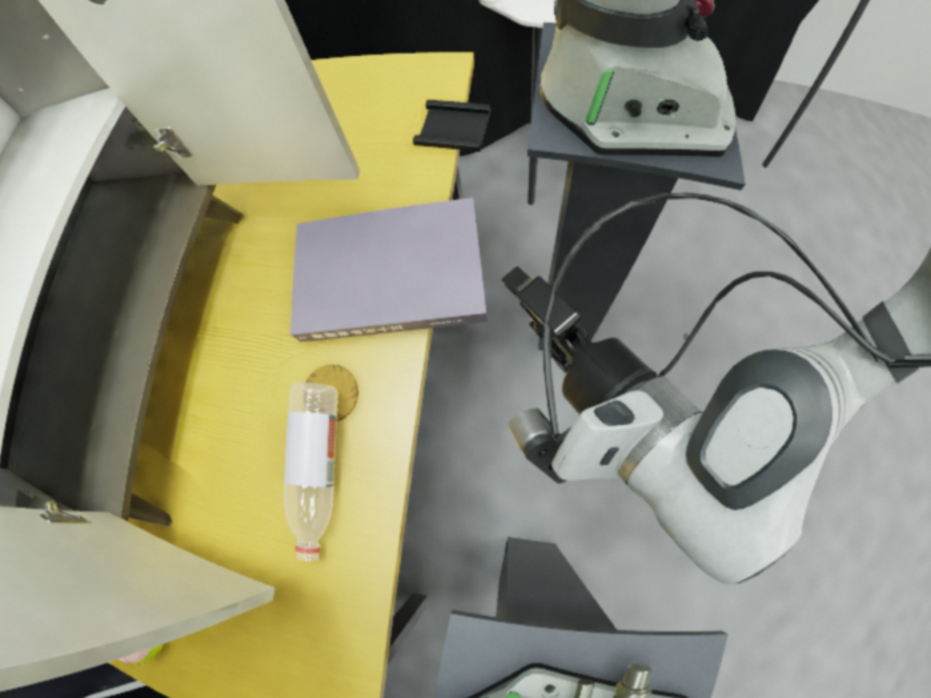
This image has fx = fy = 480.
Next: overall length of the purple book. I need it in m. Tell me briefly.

0.260 metres.

